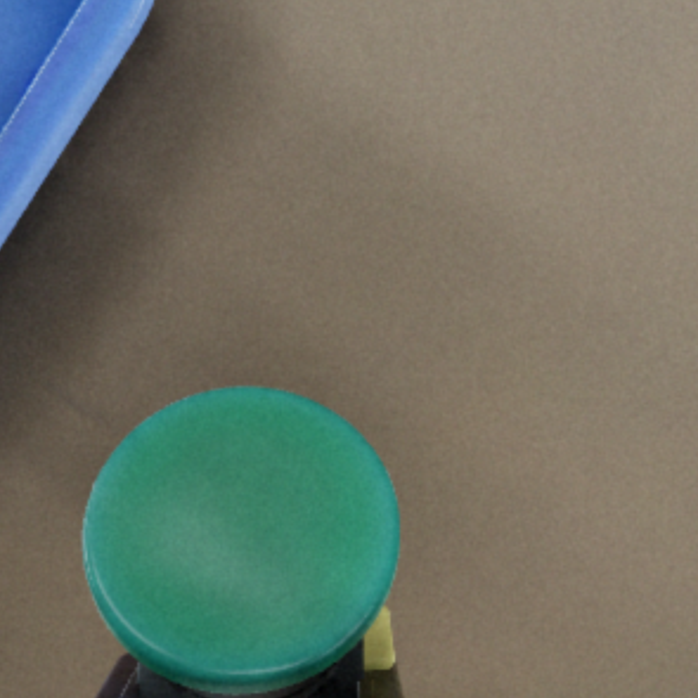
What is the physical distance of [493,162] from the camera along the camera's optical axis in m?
0.259

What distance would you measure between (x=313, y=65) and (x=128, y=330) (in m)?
0.082

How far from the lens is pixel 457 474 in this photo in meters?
0.276

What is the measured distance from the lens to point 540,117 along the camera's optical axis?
0.254 metres

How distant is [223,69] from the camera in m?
0.274

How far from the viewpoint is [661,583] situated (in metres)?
0.267

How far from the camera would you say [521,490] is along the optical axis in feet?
0.894

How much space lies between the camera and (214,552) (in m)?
0.137

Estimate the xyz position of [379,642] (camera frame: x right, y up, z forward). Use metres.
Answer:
(0.004, -0.041, 0.174)

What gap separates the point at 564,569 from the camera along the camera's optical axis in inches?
10.76

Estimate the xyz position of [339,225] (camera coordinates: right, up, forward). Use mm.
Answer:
(-2, 29, 273)

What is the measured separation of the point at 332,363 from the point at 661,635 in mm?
94
